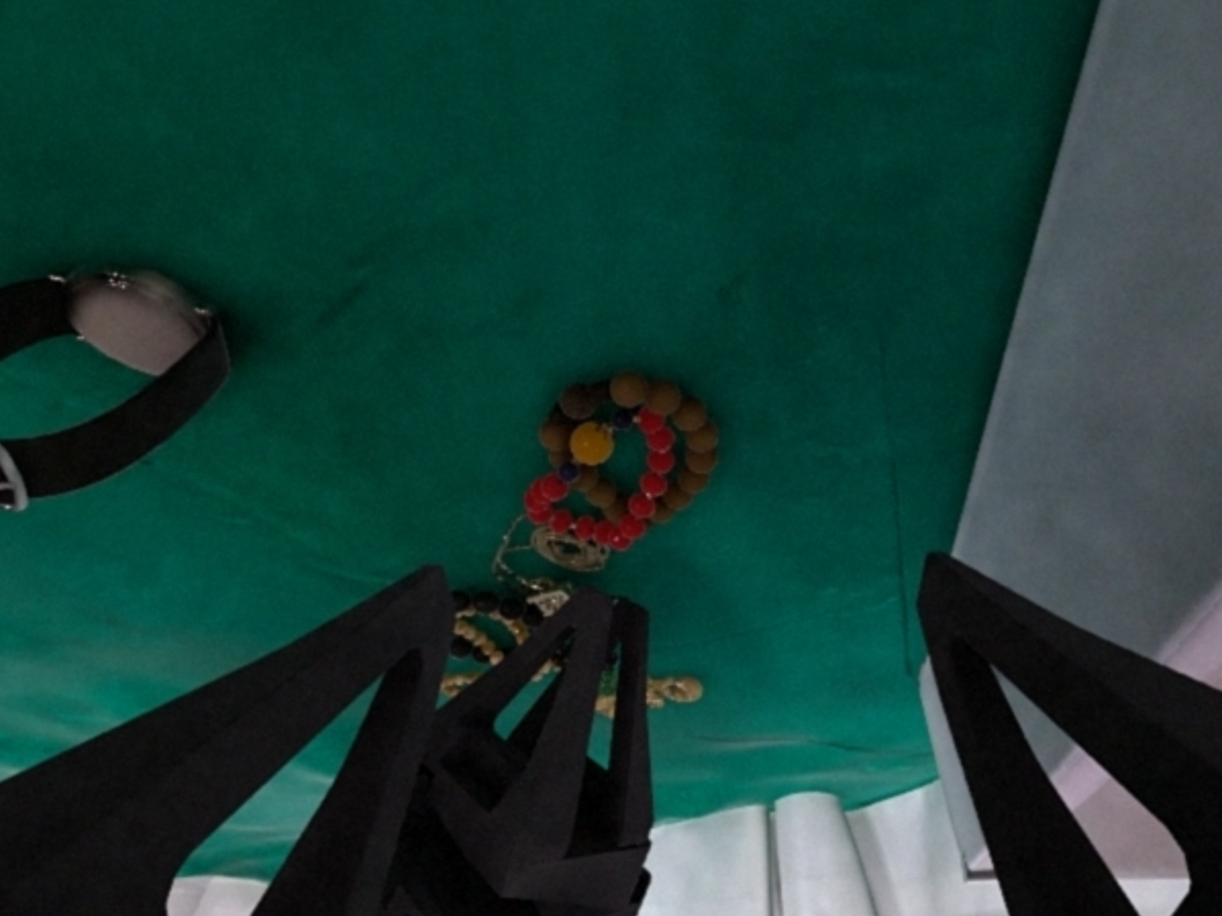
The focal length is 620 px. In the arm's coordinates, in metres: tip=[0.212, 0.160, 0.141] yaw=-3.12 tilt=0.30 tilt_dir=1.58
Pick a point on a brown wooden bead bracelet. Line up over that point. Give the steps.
Brown wooden bead bracelet: at (666, 506)
Where the gripper would land: (685, 297)
Error right in the image ≈ -0.010 m
Error up in the image ≈ -0.092 m
Image right, in the arm's axes = (cos(yaw), sin(yaw)) = (cos(-3.12), sin(-3.12)) = (-1.000, -0.022)
Image up, in the arm's axes = (-sin(yaw), cos(yaw)) = (0.022, -1.000)
Move = error right * image right + error up * image up = -0.010 * (-1.000, -0.022) + (-0.092) * (0.022, -1.000) = (0.008, 0.092) m
Target = tip + move = (0.212, 0.160) + (0.008, 0.092) = (0.220, 0.252) m
Distance to move = sqrt(0.008^2 + 0.092^2) = 0.092 m
Lined up already (within 0.02 m)? 0.092 >= 0.02, so no
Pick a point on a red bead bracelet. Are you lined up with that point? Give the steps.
Red bead bracelet: at (592, 439)
Where the gripper would land: (685, 297)
Error right in the image ≈ -0.032 m
Error up in the image ≈ -0.045 m
Image right, in the arm's axes = (cos(yaw), sin(yaw)) = (cos(-3.12), sin(-3.12)) = (-1.000, -0.022)
Image up, in the arm's axes = (-sin(yaw), cos(yaw)) = (0.022, -1.000)
Move = error right * image right + error up * image up = -0.032 * (-1.000, -0.022) + (-0.045) * (0.022, -1.000) = (0.031, 0.046) m
Target = tip + move = (0.212, 0.160) + (0.031, 0.046) = (0.243, 0.206) m
Distance to move = sqrt(0.031^2 + 0.046^2) = 0.055 m
Lined up (within 0.02 m)? 0.055 >= 0.02, so no
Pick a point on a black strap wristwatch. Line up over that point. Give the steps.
Black strap wristwatch: at (145, 311)
Where the gripper would land: (685, 297)
Error right in the image ≈ -0.154 m
Error up in the image ≈ 0.003 m
Image right, in the arm's axes = (cos(yaw), sin(yaw)) = (cos(-3.12), sin(-3.12)) = (-1.000, -0.022)
Image up, in the arm's axes = (-sin(yaw), cos(yaw)) = (0.022, -1.000)
Move = error right * image right + error up * image up = -0.154 * (-1.000, -0.022) + 0.003 * (0.022, -1.000) = (0.154, 0.000) m
Target = tip + move = (0.212, 0.160) + (0.154, 0.000) = (0.366, 0.160) m
Distance to move = sqrt(0.154^2 + 0.000^2) = 0.154 m
Lined up already (within 0.02 m)? 0.154 >= 0.02, so no
